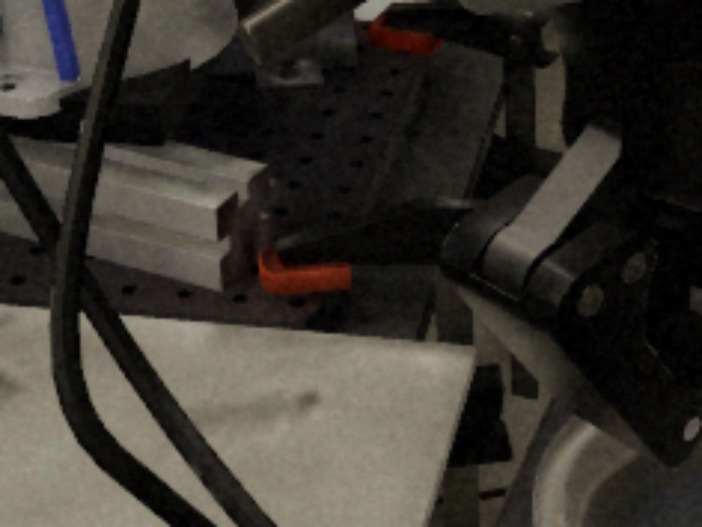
Query: Which is closest to the camera between point <150, 120> and point <593, 278>? Answer in a sentence.
Result: Checking point <150, 120> against point <593, 278>, the one with less depth is point <593, 278>.
Query: What's the distance to point <153, 46> from the camera position? Answer in a sentence.
Result: The distance between the camera and point <153, 46> comes out to 0.954 meters.
Query: Calculate the distance from point <75, 189> to point <153, 46>. Answer in a sentence.
Result: The vector from point <75, 189> to point <153, 46> has a length of 0.700 meters.
Query: Order point <691, 227> and point <159, 501> by distance to the camera: which is closest? Answer in a sentence.
Result: Comparing point <691, 227> and point <159, 501>, the smaller distance from the camera belongs to point <159, 501>.
